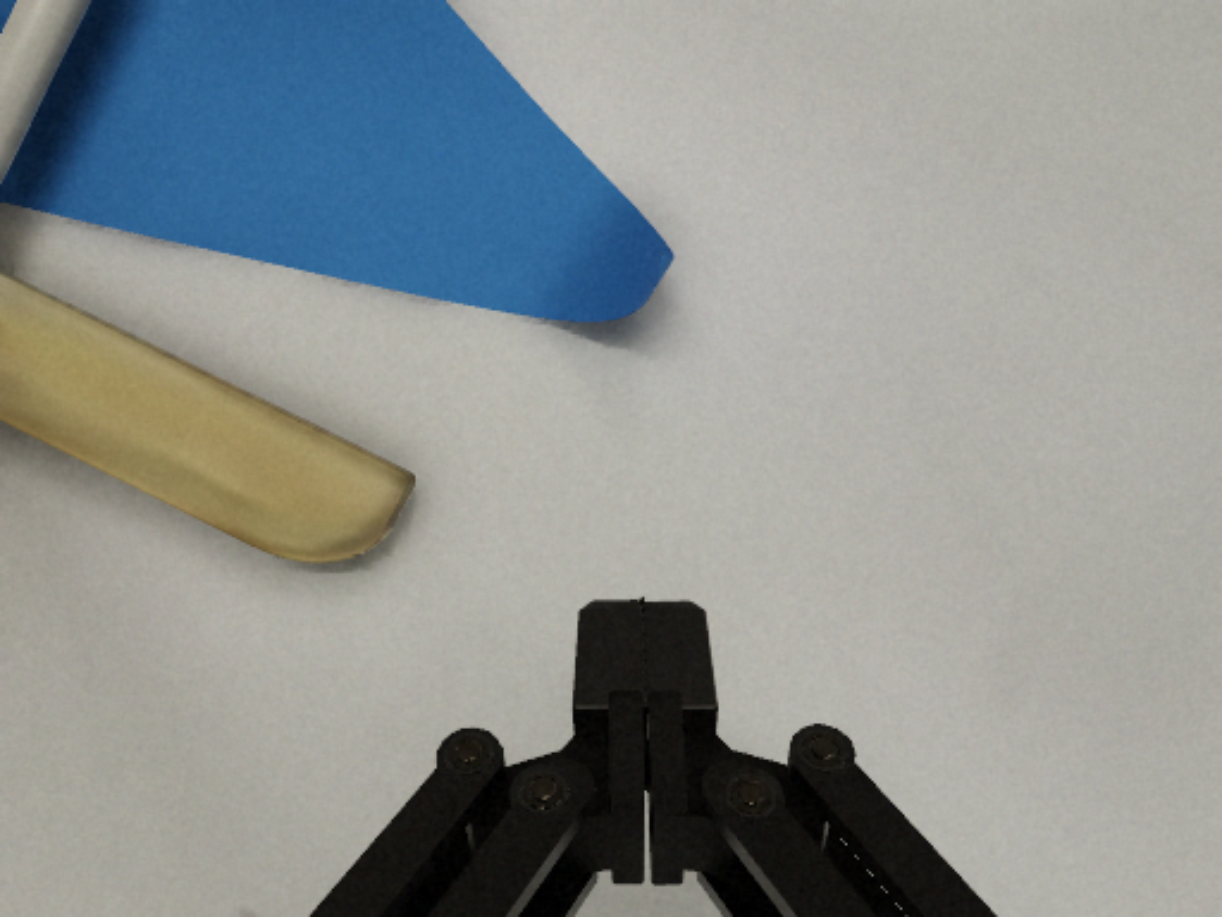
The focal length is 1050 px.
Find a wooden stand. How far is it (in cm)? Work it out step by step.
Location: (201, 471)
Opposite edges: (149, 494), (210, 372)
Apparent size = √((210 - 149)² + (494 - 372)²) = 136 px
True size ≈ 3.0 cm
Distance = focal length · true size / apparent size = 1050 · 3.0 / 136 = 23.2 cm
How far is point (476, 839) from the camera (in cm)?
11.7
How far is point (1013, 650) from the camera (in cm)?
24.7
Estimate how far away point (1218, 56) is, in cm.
24.6
